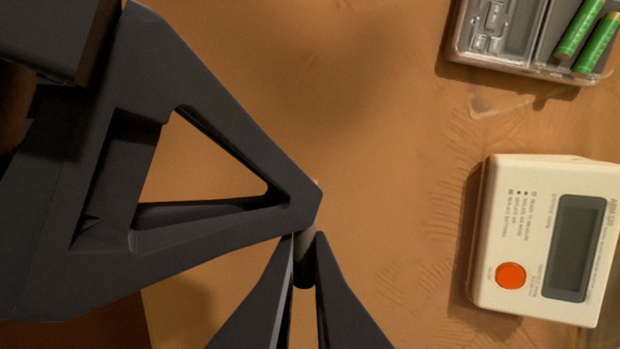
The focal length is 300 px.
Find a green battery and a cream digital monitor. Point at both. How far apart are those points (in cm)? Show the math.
Green battery: at (593, 48), depth: about 20.7 cm
Cream digital monitor: at (537, 241), depth: about 22.3 cm
Gap across the image: about 13.9 cm
Depth gap = 22.3 - 20.7 = 1.6 cm
Straight-line distance = sqrt(gap across the image^2 + depth gap^2) = sqrt(13.9^2 + 1.6^2) = 14.0 cm
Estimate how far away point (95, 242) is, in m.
0.064
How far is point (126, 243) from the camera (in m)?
0.070
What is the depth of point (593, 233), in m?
0.212
